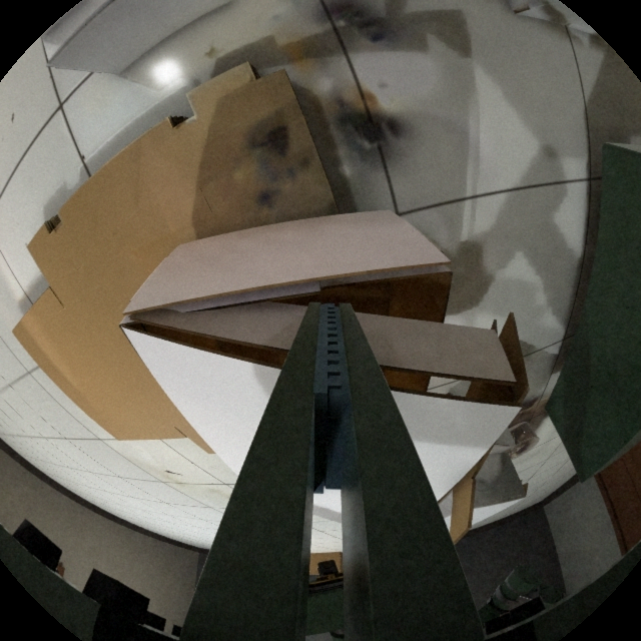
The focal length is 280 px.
Query: Is pixel (579, 338) or is pixel (466, 354) the farther one from the camera?
Result: Pixel (579, 338).
Query: Is pixel (312, 220) or is pixel (483, 390) the farther one from the camera?
Result: Pixel (312, 220).
Query: Is pixel (515, 123) or is pixel (599, 375) the farther one from the camera?
Result: Pixel (599, 375).
Query: How far does pixel (510, 177) lie from the point of view of this shot?
Result: 0.229 meters.
Query: Could you work out the distance between pixel (599, 375) and pixel (466, 354)?
Result: 0.397 meters.
Query: Checking: how far is pixel (483, 390) from pixel (510, 177)?
Result: 0.269 meters.
Query: How far is pixel (312, 220) from pixel (515, 123)?
Result: 0.257 meters.
